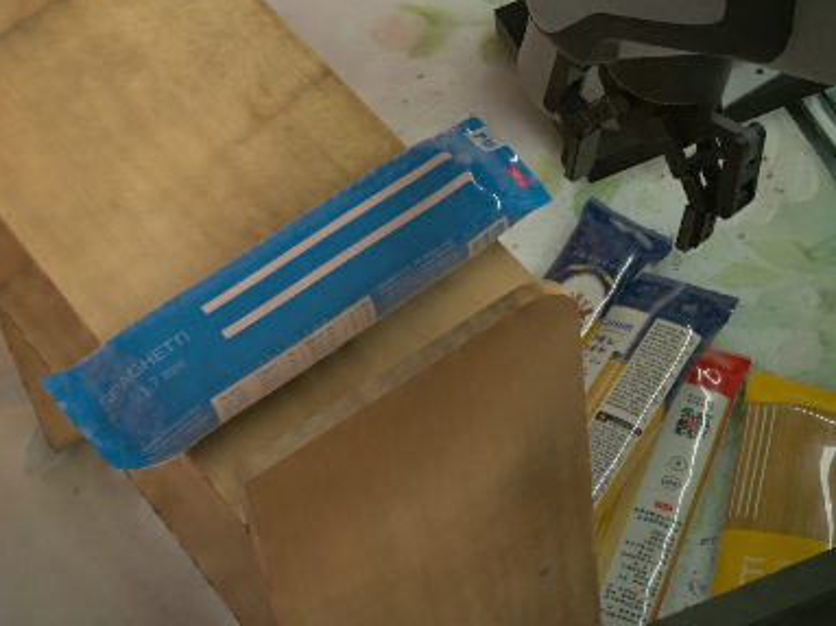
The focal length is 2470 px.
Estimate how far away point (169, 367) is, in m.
1.268
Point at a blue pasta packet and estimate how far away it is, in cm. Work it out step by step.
Pixel: (234, 328)
Endpoints: (81, 433), (521, 160)
Size in the image = √((521 − 81)² + (433 − 160)²) = 518 px
Actual size ≈ 27.8 cm
Distance = focal length × actual size ÷ size in the image = 2470 × 27.8 ÷ 518 = 132.6 cm
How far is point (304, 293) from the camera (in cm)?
127.8
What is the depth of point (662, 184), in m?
1.839
